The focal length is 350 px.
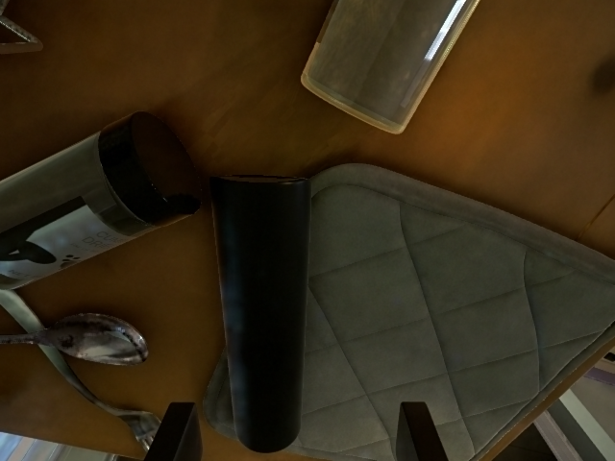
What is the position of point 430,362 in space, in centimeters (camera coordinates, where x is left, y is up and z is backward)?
(-7.6, -8.1, -21.7)

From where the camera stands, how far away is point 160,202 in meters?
0.13

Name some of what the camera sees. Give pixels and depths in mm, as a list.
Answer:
- spoon [102, 329]: 204 mm
- remote control [276, 327]: 172 mm
- fork [151, 424]: 243 mm

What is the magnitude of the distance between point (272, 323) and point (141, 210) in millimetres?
80

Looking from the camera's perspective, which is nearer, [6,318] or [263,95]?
[263,95]

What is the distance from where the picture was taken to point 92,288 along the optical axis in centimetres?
19.4

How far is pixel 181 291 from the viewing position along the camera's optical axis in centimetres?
19.6

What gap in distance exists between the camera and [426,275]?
0.613 ft

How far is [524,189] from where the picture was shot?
0.17 meters

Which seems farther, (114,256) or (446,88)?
(114,256)

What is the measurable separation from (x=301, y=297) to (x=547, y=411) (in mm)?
1519

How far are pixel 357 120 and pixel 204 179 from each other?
0.249 feet

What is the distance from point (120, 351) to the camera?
20.3cm

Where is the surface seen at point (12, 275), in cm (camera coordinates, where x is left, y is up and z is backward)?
(11.8, -1.8, -14.1)

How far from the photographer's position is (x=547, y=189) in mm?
174

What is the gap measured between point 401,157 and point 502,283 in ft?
0.30

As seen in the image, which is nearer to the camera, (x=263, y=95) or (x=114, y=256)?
(x=263, y=95)

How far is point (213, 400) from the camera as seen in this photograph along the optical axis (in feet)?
0.75
